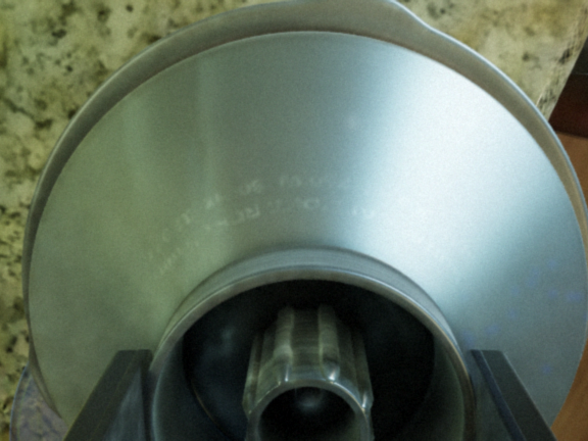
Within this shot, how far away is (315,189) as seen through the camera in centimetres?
12.7

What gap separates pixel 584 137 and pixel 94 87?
2.609 ft

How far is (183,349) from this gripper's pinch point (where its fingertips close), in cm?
2.8

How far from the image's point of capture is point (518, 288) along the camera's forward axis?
0.138 m

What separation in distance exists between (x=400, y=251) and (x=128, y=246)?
0.051 m

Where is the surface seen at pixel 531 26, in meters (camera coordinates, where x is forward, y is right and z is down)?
(0.310, 0.103, -0.084)

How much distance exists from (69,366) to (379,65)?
89 millimetres

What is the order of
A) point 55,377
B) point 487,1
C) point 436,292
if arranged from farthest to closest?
point 487,1 → point 55,377 → point 436,292

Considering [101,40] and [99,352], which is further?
[101,40]

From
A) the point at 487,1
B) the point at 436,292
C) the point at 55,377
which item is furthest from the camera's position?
the point at 487,1

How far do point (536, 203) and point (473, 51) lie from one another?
0.122 feet

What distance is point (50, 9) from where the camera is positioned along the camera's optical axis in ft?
1.025

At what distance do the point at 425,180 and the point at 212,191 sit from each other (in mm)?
39

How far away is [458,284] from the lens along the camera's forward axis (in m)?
0.128

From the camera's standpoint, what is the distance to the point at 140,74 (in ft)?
0.523

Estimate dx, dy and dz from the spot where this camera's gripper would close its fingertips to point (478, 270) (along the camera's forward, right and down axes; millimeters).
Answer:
(1, 31, -22)

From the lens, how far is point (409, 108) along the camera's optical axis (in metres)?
0.138

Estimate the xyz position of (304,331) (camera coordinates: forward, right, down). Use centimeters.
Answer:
(13.1, 0.2, 2.0)

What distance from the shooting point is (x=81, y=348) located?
0.146 meters

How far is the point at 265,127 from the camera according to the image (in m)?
0.134

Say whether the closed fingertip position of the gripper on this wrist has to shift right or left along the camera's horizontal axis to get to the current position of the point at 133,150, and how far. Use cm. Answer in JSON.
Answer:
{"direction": "left", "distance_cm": 3.4}

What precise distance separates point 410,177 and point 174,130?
0.046 metres

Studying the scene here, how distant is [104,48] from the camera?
0.316m

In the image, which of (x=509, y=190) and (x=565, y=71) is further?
(x=565, y=71)

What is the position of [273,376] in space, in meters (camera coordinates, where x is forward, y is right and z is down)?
(0.118, -0.003, 0.026)
